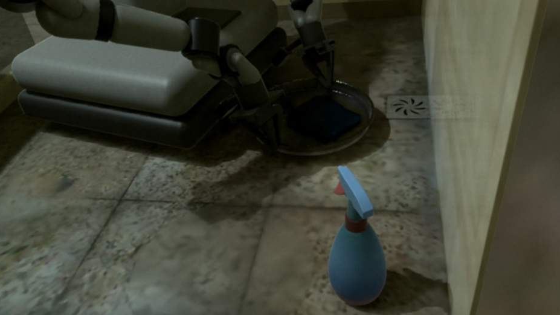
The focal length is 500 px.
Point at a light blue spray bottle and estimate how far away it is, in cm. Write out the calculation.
Pixel: (353, 285)
Edges: (328, 263), (386, 263)
Apparent span = 386 - 328 = 58 px
Physical span ~ 7.9 cm
Distance = focal length * physical span / apparent span = 500 * 7.9 / 58 = 68.1 cm
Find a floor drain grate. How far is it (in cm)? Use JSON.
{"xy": [412, 109], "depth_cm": 110.9}
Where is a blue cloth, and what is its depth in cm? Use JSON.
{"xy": [312, 119], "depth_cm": 105.7}
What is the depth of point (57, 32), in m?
0.73
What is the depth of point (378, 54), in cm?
132.2
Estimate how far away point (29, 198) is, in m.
1.01
